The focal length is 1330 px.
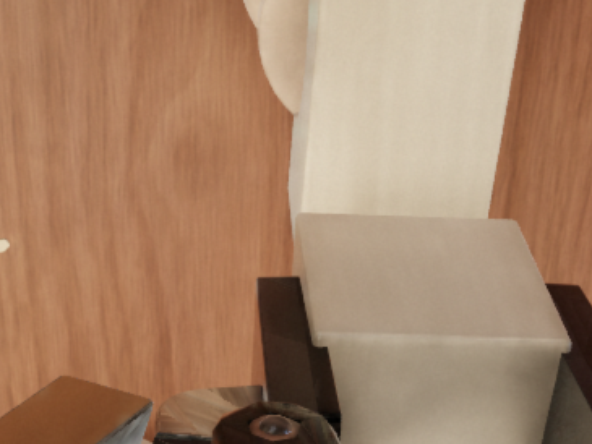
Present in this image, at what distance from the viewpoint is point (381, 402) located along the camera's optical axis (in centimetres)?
15.2

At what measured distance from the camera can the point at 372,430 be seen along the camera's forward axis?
0.504 feet

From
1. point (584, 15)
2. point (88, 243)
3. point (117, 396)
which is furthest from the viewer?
point (88, 243)

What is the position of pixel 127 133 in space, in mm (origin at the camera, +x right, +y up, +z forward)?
(-38, 20, 295)

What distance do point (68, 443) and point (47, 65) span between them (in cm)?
18.5

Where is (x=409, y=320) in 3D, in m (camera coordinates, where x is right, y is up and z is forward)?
(0.013, -0.011, 0.151)

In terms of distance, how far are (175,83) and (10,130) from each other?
0.039 metres

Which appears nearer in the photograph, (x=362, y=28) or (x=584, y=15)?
(x=362, y=28)

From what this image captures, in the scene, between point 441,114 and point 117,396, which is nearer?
point 117,396

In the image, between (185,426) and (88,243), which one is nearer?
(185,426)

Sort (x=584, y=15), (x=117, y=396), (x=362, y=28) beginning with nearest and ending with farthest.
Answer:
(x=117, y=396)
(x=362, y=28)
(x=584, y=15)

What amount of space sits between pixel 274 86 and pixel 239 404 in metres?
0.097

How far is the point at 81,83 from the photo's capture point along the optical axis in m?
0.289

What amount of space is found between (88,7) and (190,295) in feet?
0.245

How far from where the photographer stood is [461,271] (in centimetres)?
16.2

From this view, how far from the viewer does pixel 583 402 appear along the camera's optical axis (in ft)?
0.462

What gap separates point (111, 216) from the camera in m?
0.305

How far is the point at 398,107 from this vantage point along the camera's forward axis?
7.85 inches

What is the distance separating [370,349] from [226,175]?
0.157 meters

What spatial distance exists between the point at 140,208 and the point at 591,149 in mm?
102

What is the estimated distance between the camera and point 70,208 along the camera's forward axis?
304 mm

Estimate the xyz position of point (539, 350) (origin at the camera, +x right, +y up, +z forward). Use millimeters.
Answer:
(27, -14, 150)

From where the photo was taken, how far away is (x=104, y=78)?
0.947 ft
